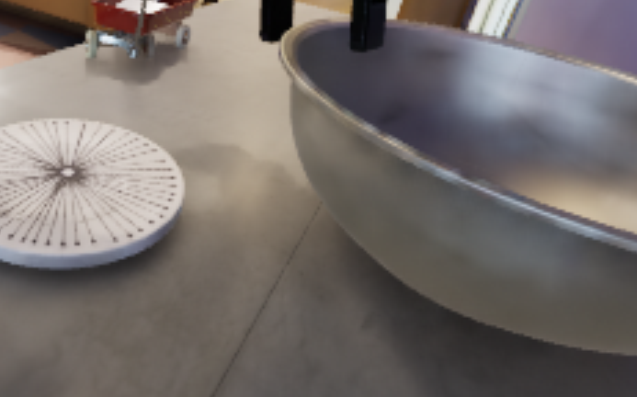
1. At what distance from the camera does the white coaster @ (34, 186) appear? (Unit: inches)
In this image, the depth of the white coaster @ (34, 186) is roughly 7.2in.
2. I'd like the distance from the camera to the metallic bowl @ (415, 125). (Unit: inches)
The camera's distance to the metallic bowl @ (415, 125) comes out to 11.8in.
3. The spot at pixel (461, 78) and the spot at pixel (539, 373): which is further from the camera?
Between the spot at pixel (461, 78) and the spot at pixel (539, 373), the more distant from the lens is the spot at pixel (461, 78).
